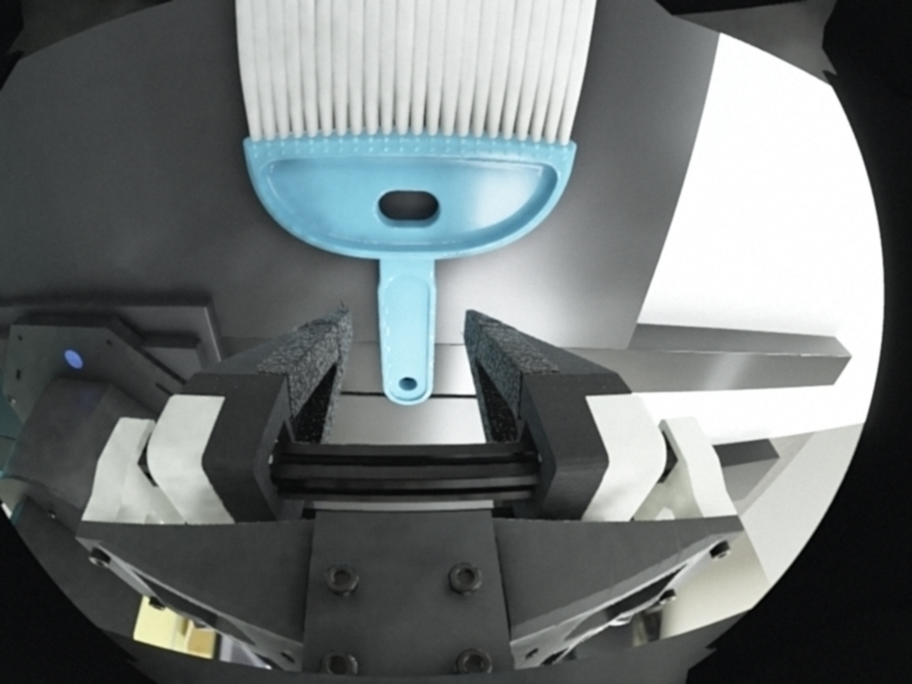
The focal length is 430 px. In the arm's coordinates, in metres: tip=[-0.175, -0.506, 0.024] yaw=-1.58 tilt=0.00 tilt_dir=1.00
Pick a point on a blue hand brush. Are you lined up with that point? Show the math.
Blue hand brush: at (333, 190)
Spot straight below the gripper: (408, 292)
Gap right in the picture ~ -0.028 m
Gap up in the picture ~ 0.047 m
Picture right, in the arm's axes = (cos(yaw), sin(yaw)) = (cos(-1.58), sin(-1.58)) = (-0.009, -1.000)
Picture up, in the arm's axes = (-sin(yaw), cos(yaw)) = (1.000, -0.009)
Move = gap right * picture right + gap up * picture up = -0.028 * (-0.009, -1.000) + 0.047 * (1.000, -0.009) = (0.047, 0.028) m
Goal = tip + move = (-0.175, -0.506) + (0.047, 0.028) = (-0.128, -0.478) m
Distance to move = sqrt(0.047**2 + 0.028**2) = 0.055 m
Lined up (within 0.02 m)? 0.055 >= 0.02, so no
